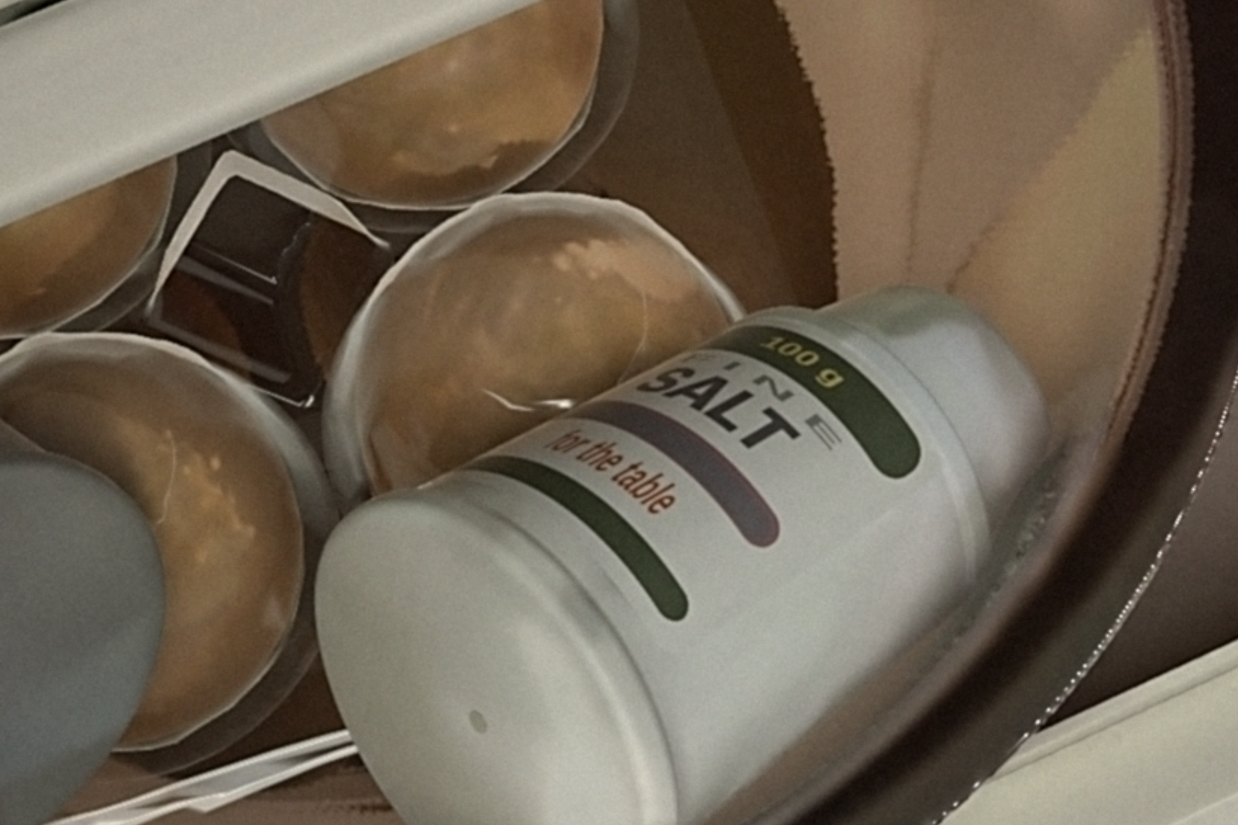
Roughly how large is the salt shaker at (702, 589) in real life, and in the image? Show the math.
Physical size ≈ 7.5 cm
Edge pixels: (360, 756), (1050, 420)
Size in the image = sqrt((1050 - 360)^2 + (756 - 420)^2) = 767 px
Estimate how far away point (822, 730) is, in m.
0.383
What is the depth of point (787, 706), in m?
0.344
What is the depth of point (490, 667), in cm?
33.8
